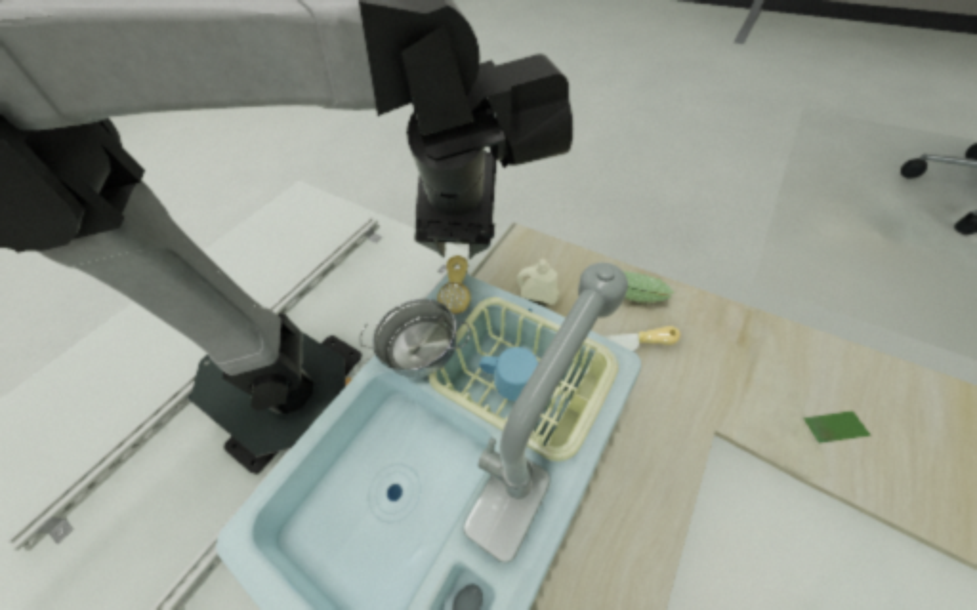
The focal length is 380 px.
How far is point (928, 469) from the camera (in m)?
0.423
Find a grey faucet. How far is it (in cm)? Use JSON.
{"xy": [510, 509], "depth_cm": 33.5}
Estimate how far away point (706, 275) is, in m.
1.534
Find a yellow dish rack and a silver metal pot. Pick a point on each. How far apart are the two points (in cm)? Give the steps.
Yellow dish rack: at (579, 424), depth ≈ 38.4 cm
Silver metal pot: at (428, 344), depth ≈ 45.1 cm
Offset in the image plane ≈ 18.1 cm
Depth offset = 45.1 - 38.4 = 6.7 cm
Distance = sqrt(offset in the image plane^2 + depth offset^2) = sqrt(18.1^2 + 6.7^2) = 19.3 cm
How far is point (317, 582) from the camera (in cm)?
37.1
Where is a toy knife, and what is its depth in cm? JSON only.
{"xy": [657, 336], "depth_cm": 52.5}
